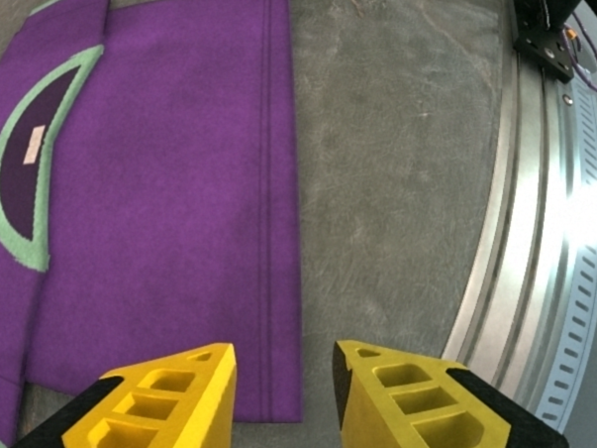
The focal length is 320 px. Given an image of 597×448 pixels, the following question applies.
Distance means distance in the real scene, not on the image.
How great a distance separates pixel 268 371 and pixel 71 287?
0.363 feet

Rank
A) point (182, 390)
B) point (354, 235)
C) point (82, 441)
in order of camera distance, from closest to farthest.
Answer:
point (82, 441) < point (182, 390) < point (354, 235)

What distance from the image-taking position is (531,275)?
163mm

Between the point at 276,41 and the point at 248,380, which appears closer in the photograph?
the point at 248,380

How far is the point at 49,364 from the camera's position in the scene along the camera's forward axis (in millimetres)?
122

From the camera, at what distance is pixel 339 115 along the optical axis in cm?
17.3

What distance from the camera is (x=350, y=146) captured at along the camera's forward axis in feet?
0.551

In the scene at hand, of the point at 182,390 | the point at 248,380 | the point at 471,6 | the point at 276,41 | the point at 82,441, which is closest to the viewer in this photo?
the point at 82,441

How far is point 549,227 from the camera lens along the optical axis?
0.543 ft

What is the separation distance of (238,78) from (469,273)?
0.174m

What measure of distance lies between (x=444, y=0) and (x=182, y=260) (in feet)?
0.983

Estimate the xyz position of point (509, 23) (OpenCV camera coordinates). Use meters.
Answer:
(0.216, -0.198, 0.223)

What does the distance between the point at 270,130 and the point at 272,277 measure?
0.252 ft

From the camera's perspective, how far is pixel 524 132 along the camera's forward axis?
0.184 m

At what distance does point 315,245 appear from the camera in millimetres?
152

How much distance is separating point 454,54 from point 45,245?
0.302m

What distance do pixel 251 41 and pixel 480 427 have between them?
8.52 inches

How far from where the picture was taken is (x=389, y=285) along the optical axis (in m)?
0.149

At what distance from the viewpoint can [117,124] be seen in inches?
6.31

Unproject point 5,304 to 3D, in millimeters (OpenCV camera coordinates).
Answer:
(-169, 49, 123)

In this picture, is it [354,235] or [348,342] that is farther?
[354,235]

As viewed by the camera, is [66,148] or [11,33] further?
[11,33]

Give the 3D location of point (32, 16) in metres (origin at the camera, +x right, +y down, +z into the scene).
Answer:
(-0.278, -0.218, 0.194)
